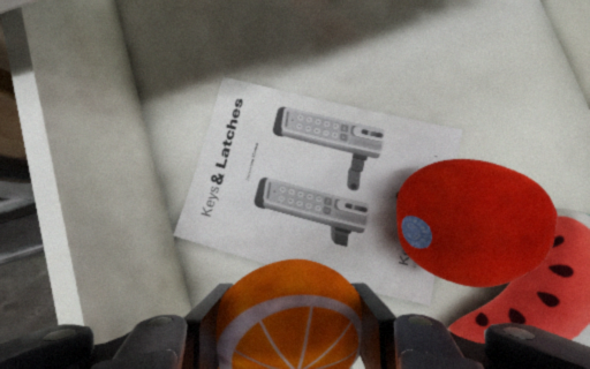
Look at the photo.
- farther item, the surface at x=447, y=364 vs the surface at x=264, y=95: surface at x=264, y=95
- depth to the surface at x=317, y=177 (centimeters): 21.0
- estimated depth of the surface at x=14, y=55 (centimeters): 13.6
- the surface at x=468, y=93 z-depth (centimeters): 21.2
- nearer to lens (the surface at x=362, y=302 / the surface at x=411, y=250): surface at x=362, y=302
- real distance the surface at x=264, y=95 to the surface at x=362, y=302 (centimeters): 18.8
